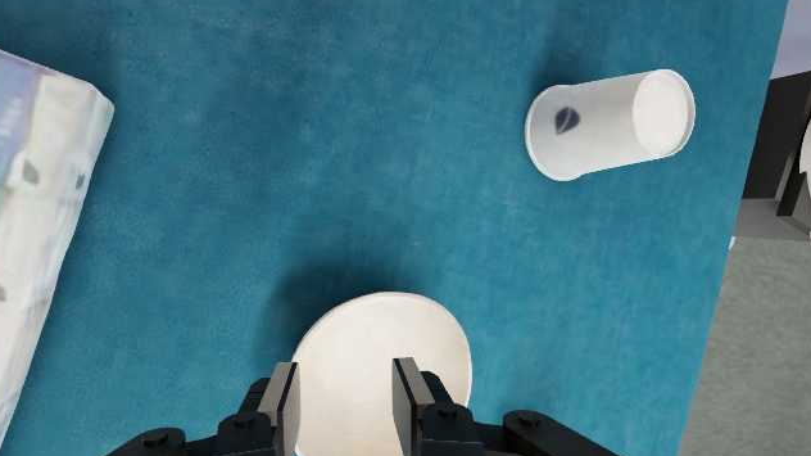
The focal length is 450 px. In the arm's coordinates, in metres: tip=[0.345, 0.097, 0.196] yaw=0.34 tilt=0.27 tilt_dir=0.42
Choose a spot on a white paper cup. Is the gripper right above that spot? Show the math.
White paper cup: pixel (615, 114)
Spot straight below the gripper: (280, 299)
Gap right in the picture: about 0.198 m
Gap up in the picture: about 0.113 m
Picture right, in the arm's axes = (cos(yaw), sin(yaw)) = (cos(0.34), sin(0.34)) = (0.943, 0.333)
Picture up, in the arm's axes = (-sin(yaw), cos(yaw)) = (-0.333, 0.943)
Move = gap right * picture right + gap up * picture up = 0.198 * (0.943, 0.333) + 0.113 * (-0.333, 0.943) = (0.149, 0.172) m
New position = tip + move = (0.345, 0.097) + (0.149, 0.172) = (0.494, 0.269) m
Distance to move = sqrt(0.149^2 + 0.172^2) = 0.228 m
Lined up (within 0.02 m)? 0.228 >= 0.02, so no
